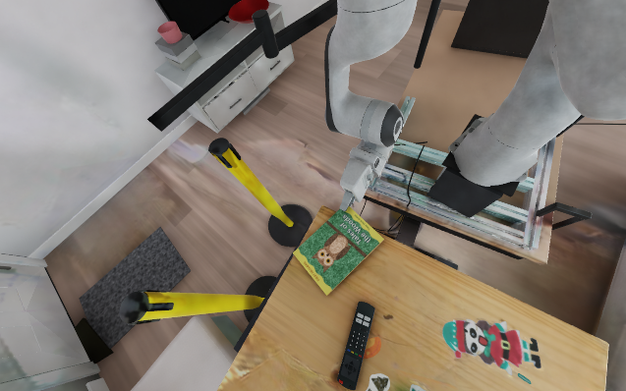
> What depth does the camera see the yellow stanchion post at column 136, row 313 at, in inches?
20.6 in.
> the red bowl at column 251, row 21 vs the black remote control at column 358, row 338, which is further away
Probably the red bowl.
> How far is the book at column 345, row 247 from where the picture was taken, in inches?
I'd estimate 22.3 in.
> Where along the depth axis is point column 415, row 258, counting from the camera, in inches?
Point column 415, row 258 sits about 21.6 in away.
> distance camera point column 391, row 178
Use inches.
Approximately 33.7 in.
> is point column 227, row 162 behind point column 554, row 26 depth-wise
yep
